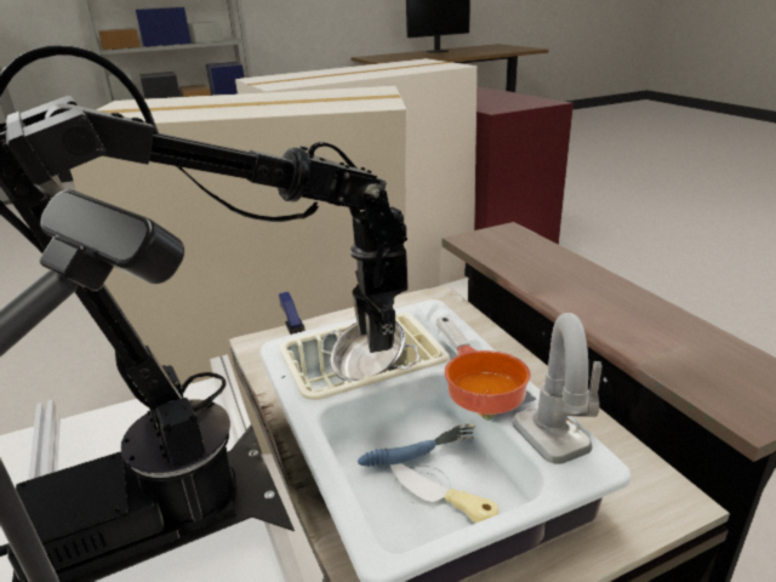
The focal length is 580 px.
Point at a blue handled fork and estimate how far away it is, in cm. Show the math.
Position in the image: (449, 435)
Endpoints: (360, 464), (472, 432)
Size in the image = √((472 - 360)² + (464 - 432)²) = 116 px
True size ≈ 13.5 cm
Depth = focal length · true size / size in the image = 580 · 13.5 / 116 = 67.5 cm
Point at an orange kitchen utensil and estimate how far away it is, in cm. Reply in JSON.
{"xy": [468, 378], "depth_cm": 66.7}
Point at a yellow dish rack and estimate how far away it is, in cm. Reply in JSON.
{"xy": [424, 341], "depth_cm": 74.5}
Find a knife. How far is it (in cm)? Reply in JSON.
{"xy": [411, 481], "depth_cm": 60.4}
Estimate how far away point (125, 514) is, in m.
0.52
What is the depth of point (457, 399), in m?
0.61
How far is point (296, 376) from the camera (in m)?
0.68
